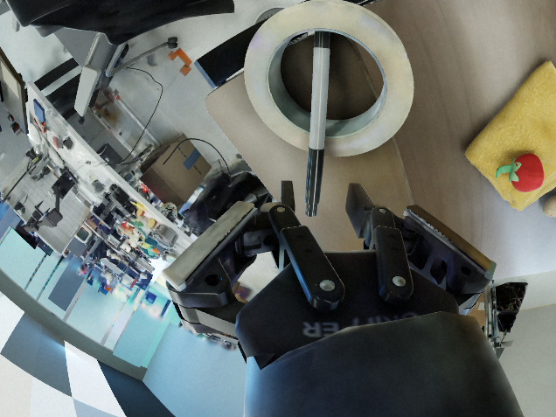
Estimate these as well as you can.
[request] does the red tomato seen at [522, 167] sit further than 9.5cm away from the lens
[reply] Yes
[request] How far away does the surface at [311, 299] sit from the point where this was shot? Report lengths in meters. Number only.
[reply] 0.074
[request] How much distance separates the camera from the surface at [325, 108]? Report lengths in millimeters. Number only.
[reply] 157
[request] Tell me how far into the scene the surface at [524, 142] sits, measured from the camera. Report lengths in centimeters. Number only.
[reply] 19.3
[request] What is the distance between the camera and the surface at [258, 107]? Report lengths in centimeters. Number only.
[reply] 17.4
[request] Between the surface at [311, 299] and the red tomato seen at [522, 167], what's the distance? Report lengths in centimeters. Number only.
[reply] 31.9
